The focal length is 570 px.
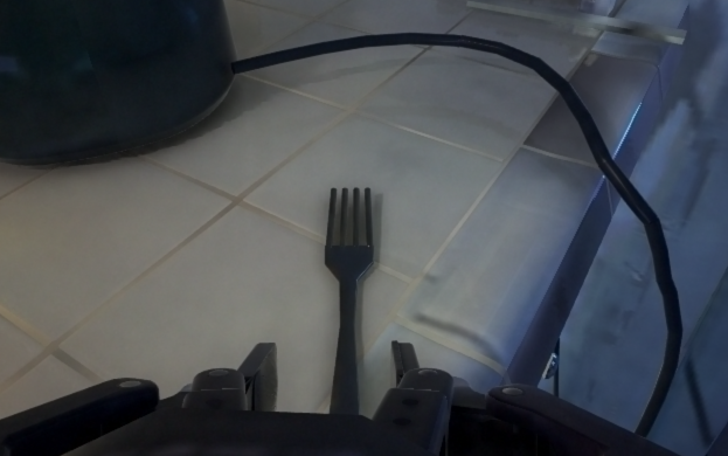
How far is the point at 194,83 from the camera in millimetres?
327

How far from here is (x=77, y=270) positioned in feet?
0.85

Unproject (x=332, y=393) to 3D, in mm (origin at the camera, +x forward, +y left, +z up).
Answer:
(207, 11, -59)

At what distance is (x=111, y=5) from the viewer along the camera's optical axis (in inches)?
11.10

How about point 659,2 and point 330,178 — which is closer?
point 330,178

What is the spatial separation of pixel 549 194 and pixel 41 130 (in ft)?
0.87

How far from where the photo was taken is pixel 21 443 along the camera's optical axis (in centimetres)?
10.1

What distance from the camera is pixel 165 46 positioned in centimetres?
30.3

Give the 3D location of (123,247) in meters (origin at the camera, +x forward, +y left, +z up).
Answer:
(0.270, 0.113, -0.009)

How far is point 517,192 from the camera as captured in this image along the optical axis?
30.0 cm

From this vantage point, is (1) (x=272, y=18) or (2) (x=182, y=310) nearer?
(2) (x=182, y=310)

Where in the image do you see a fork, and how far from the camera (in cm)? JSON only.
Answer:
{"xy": [347, 264], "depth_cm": 25.5}

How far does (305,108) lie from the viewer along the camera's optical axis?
367mm

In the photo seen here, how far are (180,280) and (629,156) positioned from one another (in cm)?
27.3

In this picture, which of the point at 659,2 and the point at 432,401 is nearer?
the point at 432,401

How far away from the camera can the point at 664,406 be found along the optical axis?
0.91m

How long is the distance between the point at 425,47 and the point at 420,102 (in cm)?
8.6

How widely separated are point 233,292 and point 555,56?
1.008 feet
